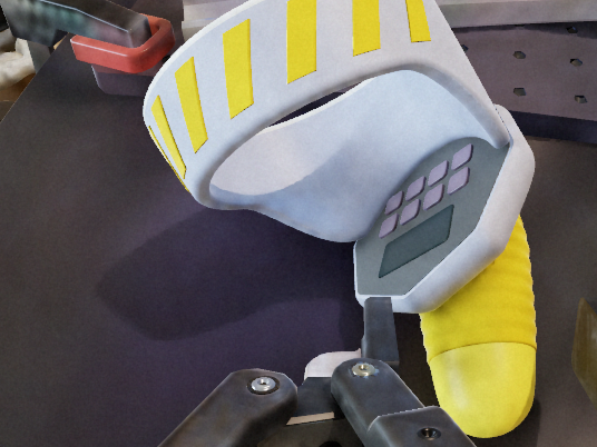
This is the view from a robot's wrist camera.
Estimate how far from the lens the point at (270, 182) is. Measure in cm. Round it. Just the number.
21

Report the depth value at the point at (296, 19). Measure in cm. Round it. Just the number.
14

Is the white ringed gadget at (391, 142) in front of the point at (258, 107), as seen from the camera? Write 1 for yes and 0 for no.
0

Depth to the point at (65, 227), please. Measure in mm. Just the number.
239

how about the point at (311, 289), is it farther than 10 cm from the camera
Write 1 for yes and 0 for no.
1

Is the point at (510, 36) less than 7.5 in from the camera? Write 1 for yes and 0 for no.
0

